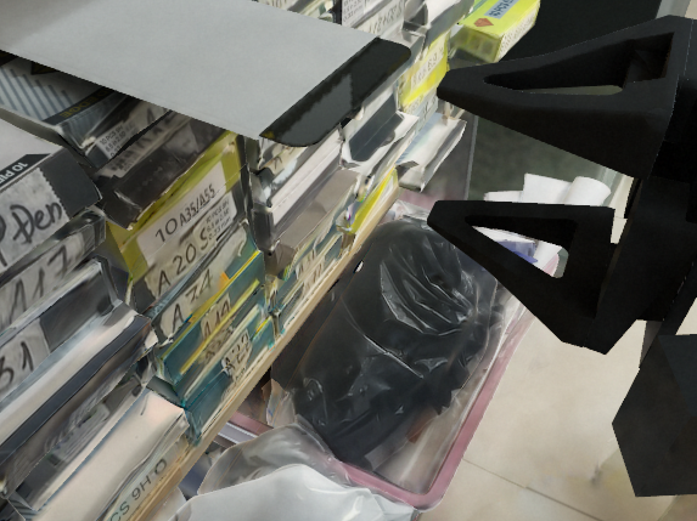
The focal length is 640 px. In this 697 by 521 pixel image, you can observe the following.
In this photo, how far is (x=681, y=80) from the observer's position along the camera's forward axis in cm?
18.2

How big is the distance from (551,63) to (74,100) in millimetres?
189

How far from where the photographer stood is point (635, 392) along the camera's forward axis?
0.167 metres

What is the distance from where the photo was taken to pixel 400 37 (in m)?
0.491

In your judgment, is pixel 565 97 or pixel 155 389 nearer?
pixel 565 97

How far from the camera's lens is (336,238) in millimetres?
529

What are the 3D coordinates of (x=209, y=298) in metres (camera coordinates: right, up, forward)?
(-0.083, -0.024, 0.388)

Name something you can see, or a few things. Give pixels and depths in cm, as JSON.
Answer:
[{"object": "pink basket", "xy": [421, 471], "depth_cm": 61.8}, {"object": "flat grey panel", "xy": [138, 33], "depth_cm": 28.9}]

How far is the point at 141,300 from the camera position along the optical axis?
336 millimetres

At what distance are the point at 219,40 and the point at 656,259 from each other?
7.73 inches

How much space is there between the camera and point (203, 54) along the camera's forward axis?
27.5cm

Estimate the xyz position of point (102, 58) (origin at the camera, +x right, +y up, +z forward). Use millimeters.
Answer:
(-99, 80, 274)

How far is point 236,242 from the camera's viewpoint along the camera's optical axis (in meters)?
0.395

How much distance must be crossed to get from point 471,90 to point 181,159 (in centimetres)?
15.3

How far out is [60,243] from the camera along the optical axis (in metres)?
0.272

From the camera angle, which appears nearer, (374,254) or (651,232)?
(651,232)

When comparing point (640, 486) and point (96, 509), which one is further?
point (96, 509)

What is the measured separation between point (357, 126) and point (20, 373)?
29.9 centimetres
